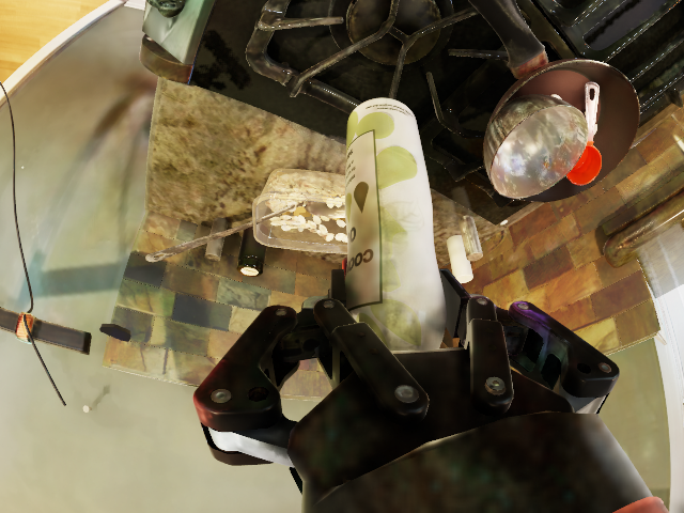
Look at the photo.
Input: How much depth separates the grate near x=562, y=16 from the small cylinder near x=469, y=251?
(1) 7.8 cm (2) 15.9 cm (3) 32.2 cm (4) 3.9 cm
Output: 3
Input: Which is further off, the silver metal bowl near x=515, y=170 or point x=57, y=169?
(1) point x=57, y=169 (2) the silver metal bowl near x=515, y=170
Output: 1
Input: Depth reading at point x=74, y=255?
(1) 67.5 cm (2) 110.8 cm (3) 25.1 cm (4) 41.1 cm
Output: 4
Input: Okay, how far behind point x=433, y=437 does point x=150, y=388 sit?
(1) 67.0 cm (2) 17.1 cm (3) 33.9 cm
Output: 3
Input: For point x=294, y=270 and point x=149, y=267, which is farther from the camera?
(1) point x=149, y=267 (2) point x=294, y=270
Output: 2
Input: How far apart are the grate near x=562, y=16 and point x=74, y=255 in real space, point to point?
(1) 74.5 cm (2) 104.5 cm
Output: 1
Input: Using depth, how far is the small cylinder near x=469, y=251 from the silver metal bowl near x=515, y=170?
(1) 84.9 cm (2) 42.8 cm (3) 21.6 cm (4) 168.5 cm
Output: 3
Input: From this vantage point, how far off is point x=133, y=162?
(1) 166.7 cm (2) 31.0 cm (3) 95.2 cm (4) 54.3 cm
Output: 4
